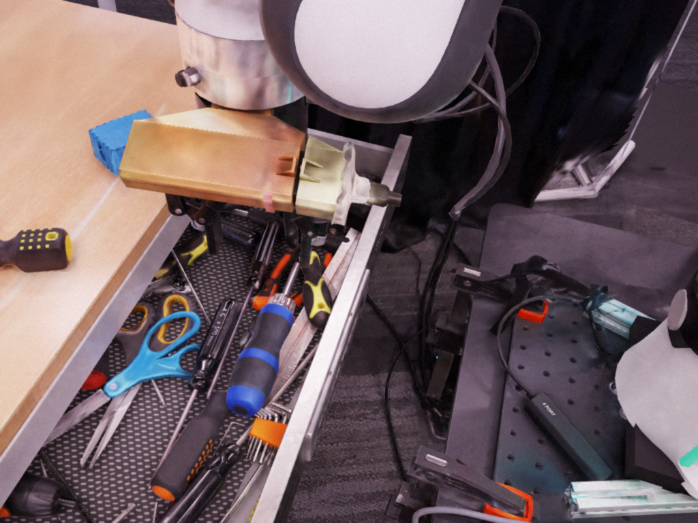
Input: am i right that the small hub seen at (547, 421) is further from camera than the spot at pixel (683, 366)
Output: yes
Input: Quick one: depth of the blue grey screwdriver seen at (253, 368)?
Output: about 59.7 cm
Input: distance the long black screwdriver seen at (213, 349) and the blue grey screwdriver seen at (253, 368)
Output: about 5.4 cm
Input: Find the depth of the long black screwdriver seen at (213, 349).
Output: about 62.7 cm
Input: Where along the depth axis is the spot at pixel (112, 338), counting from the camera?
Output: about 58.1 cm
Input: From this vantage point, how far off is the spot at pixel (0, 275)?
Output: about 54.8 cm
